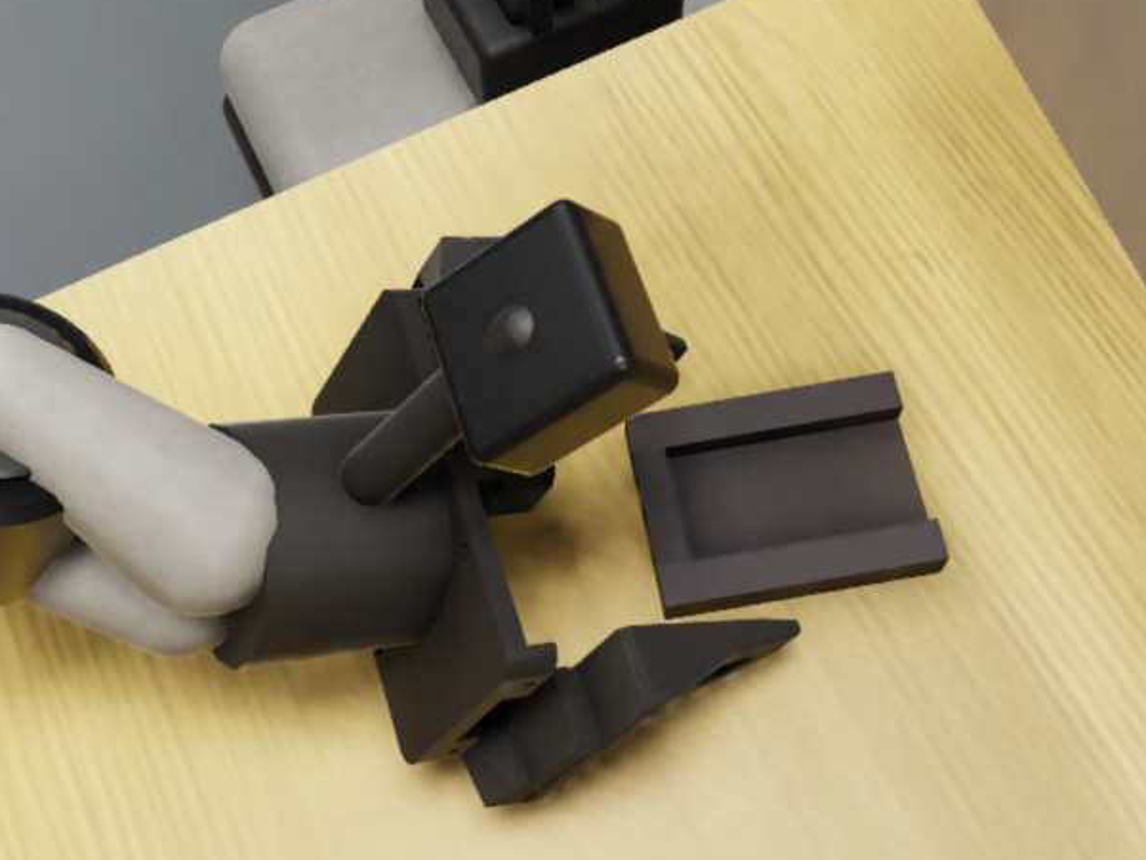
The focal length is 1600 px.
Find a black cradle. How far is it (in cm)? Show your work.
Position in the image: (805, 519)
Endpoints: (642, 518), (915, 471)
Size in pixels = sqrt((915 - 642)^2 + (518 - 471)^2) = 277 px
Physical size ≈ 8.0 cm
Distance from the camera = focal length * physical size / size in pixels = 1600 * 8.0 / 277 = 46.2 cm
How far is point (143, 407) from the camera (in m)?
0.341
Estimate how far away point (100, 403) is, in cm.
33.3
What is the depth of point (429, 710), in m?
0.381
